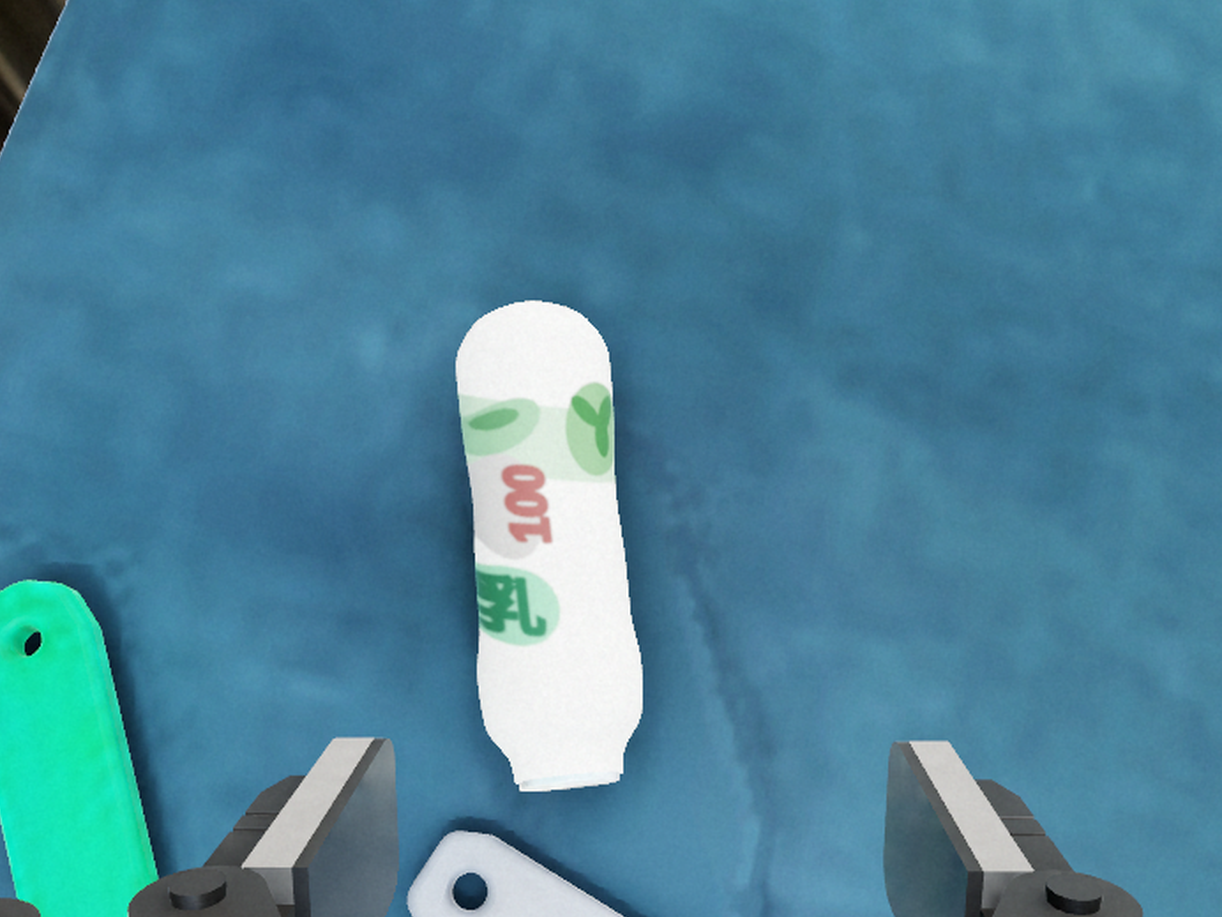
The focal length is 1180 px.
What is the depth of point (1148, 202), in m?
0.32
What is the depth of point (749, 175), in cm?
31.7
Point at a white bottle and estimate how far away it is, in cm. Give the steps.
Location: (560, 560)
Endpoints: (522, 302), (570, 787)
Size in pixels = sqrt((570 - 522)^2 + (787 - 302)^2) = 487 px
Physical size: about 10.7 cm
Depth = focal length * physical size / size in pixels = 1180 * 10.7 / 487 = 25.9 cm
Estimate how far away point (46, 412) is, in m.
0.29
